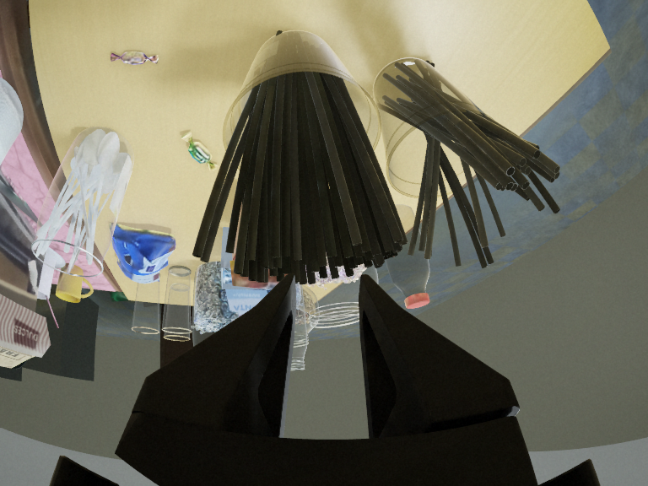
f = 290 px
Query: How far does the camera sit from the yellow mug at (69, 289)?
Result: 0.491 m.
Query: Tell me the depth offset from the black straw at (552, 202) to the clear cup at (401, 93).
Result: 0.060 m.
Query: Looking at this photo, what's the depth of the surface at (19, 199)?
Result: 0.287 m.
Query: Tell me the distance from the viewpoint to the surface at (431, 349).
Result: 0.056 m.
Query: Who is nearer to the camera, the surface at (159, 235) or the surface at (121, 60)?
Result: The surface at (121, 60).
Query: What's nearer the camera in this picture, the surface at (321, 237) or the surface at (269, 417)?
Result: The surface at (269, 417).
Query: I want to know how far the surface at (250, 275) is from the camera.
Result: 0.188 m.
